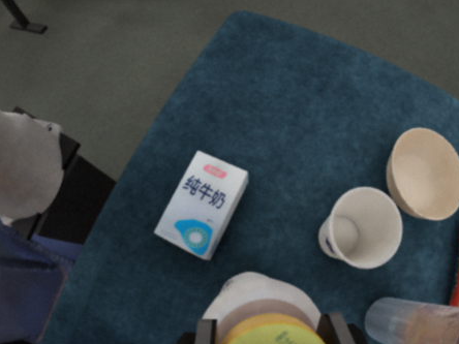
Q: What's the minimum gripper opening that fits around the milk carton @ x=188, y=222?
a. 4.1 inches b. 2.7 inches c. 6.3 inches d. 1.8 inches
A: b.
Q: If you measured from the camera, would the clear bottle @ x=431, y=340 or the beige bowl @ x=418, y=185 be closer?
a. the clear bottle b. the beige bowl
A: a.
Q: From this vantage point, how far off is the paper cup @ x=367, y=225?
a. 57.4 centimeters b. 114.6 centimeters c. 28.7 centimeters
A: c.
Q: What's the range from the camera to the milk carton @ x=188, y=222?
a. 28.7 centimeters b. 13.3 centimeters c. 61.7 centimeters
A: a.
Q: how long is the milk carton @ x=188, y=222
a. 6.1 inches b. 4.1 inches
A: b.
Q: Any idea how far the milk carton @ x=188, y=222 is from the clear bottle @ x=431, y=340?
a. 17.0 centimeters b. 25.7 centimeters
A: b.
